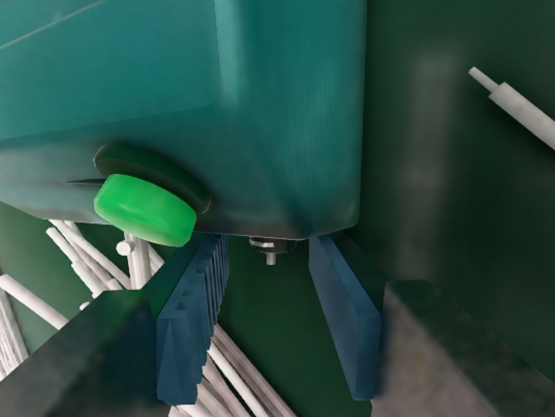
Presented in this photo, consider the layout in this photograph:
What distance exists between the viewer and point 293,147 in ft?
0.139

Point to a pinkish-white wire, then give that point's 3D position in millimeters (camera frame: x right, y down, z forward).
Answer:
(260, 394), at (-7, 79, 115)

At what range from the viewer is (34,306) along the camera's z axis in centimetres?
9.2

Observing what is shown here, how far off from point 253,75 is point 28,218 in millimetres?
237

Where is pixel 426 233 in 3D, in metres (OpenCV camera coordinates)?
(0.043, 0.007, 0.081)

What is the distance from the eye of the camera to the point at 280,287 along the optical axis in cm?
10.8

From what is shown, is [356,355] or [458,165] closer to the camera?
[356,355]

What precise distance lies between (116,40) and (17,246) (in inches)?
10.10

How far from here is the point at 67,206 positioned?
73 millimetres

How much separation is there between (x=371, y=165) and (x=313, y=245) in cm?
3.0

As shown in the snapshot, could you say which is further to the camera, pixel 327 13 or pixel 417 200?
pixel 417 200

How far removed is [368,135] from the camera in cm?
8.5

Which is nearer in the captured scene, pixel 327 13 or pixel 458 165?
pixel 327 13

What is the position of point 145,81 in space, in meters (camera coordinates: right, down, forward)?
(-0.015, -0.014, 0.034)

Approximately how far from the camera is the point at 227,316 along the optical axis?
0.404 feet

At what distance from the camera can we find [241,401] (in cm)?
12.8

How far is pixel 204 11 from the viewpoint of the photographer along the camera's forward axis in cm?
2.9

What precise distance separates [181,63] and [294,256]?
3.17 inches
